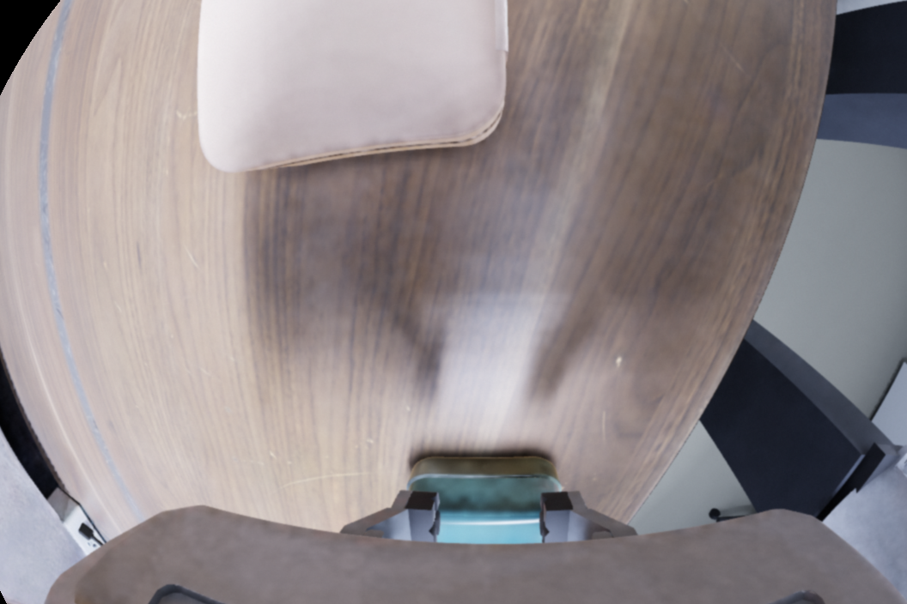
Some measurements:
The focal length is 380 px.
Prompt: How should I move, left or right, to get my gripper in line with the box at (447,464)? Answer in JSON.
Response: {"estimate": "left"}

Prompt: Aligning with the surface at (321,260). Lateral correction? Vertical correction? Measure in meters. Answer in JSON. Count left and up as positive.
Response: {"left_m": 0.07, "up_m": 0.10}

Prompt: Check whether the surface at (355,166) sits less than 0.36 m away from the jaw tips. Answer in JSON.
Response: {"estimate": true}

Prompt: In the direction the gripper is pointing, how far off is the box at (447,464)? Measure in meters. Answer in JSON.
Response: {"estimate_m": 0.05}

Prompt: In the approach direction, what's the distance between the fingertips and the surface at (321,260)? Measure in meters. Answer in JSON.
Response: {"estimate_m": 0.02}

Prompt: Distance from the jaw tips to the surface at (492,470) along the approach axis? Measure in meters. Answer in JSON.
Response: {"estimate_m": 0.05}

